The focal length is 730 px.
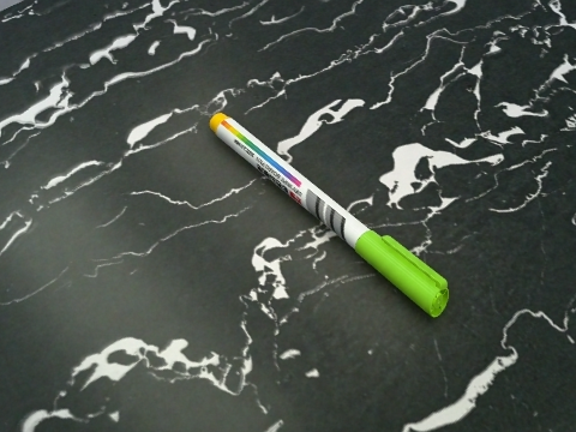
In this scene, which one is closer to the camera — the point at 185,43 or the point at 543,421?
the point at 543,421

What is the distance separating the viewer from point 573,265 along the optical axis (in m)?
0.28

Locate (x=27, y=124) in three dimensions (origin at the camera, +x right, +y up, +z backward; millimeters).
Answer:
(-127, 45, -362)

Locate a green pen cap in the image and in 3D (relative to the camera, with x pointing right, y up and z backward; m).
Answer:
(420,276), at (0.049, -0.023, -0.268)

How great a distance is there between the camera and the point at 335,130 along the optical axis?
0.34m

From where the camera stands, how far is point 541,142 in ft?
1.06

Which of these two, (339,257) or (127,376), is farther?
(339,257)

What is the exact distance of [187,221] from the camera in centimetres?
31.2

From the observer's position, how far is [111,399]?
0.860 feet

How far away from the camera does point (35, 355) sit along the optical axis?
27.7 centimetres

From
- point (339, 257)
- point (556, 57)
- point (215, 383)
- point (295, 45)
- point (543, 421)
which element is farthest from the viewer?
point (295, 45)

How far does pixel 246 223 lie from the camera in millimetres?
308

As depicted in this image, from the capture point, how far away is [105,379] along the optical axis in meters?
0.27

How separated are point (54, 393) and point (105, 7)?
24.0 centimetres

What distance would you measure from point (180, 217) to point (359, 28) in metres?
0.15

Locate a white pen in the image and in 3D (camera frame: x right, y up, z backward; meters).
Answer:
(315,203), at (0.011, 0.005, -0.299)

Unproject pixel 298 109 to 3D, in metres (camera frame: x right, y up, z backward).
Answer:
(0.005, 0.051, -0.351)

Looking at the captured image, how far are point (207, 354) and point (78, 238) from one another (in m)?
0.08

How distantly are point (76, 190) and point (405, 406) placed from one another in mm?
175
